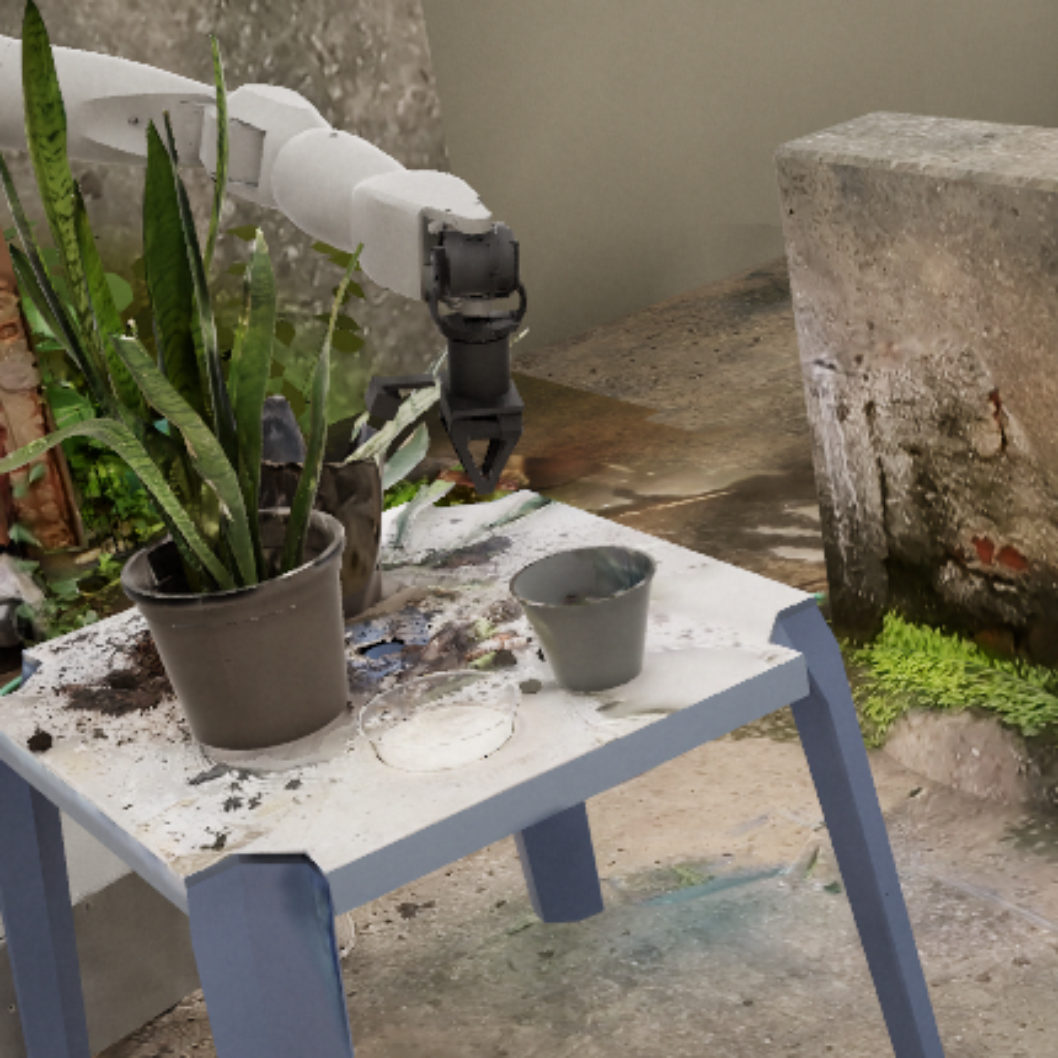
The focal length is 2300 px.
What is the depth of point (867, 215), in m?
2.98
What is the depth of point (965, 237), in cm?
283.5
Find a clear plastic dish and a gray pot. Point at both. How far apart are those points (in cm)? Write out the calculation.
Clear plastic dish: pixel (421, 729), depth ≈ 201.6 cm
Gray pot: pixel (581, 633), depth ≈ 198.2 cm
Gap in the image plane ≈ 16.1 cm
Depth gap = 201.6 − 198.2 = 3.4 cm
Straight-line distance = √(gap in the image plane² + depth gap²) = √(16.1² + 3.4²) = 16.5 cm
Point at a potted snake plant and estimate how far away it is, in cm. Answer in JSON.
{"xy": [239, 596], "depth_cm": 195.5}
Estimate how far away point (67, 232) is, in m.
2.00
